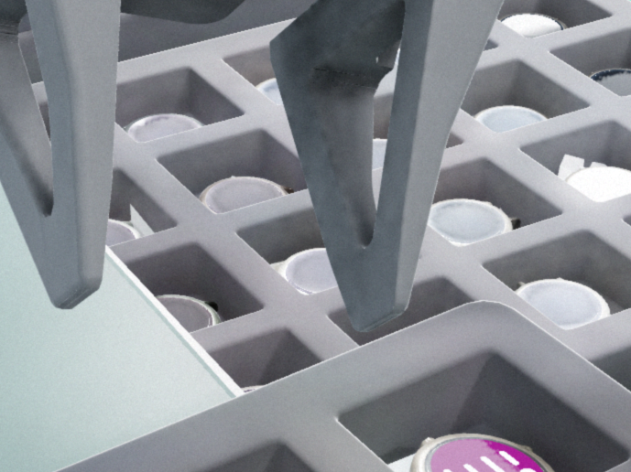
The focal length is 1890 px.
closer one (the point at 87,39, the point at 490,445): point at 87,39
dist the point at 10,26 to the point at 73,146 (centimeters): 4.8
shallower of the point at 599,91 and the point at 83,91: point at 83,91
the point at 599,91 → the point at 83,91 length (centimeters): 59.6
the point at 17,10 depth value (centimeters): 34.4
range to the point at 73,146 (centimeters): 31.0
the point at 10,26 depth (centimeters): 34.8
